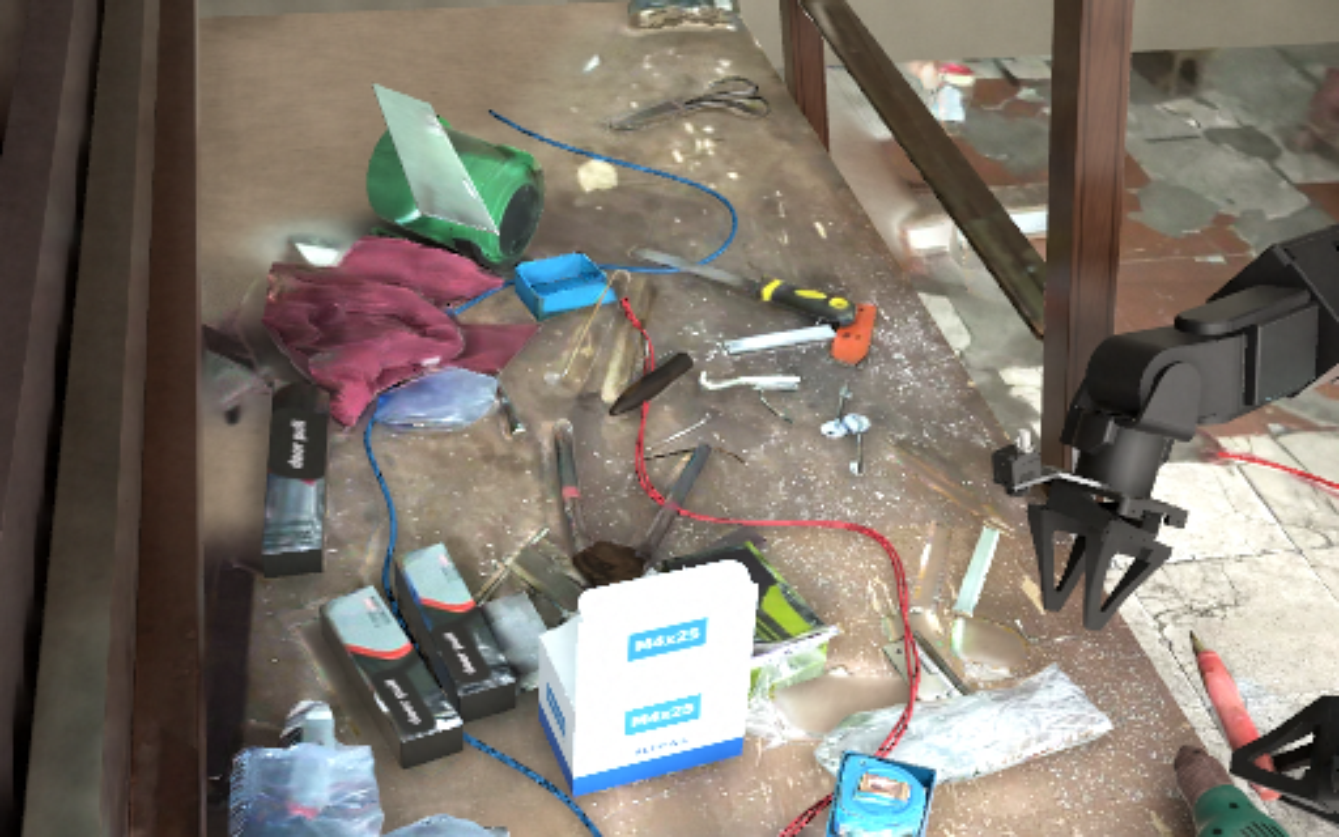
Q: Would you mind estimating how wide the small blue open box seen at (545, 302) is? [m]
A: 0.09
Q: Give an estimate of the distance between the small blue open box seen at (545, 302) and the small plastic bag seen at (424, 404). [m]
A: 0.20
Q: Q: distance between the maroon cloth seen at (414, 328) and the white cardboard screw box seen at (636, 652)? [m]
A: 0.58
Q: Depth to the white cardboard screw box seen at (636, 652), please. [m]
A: 1.15
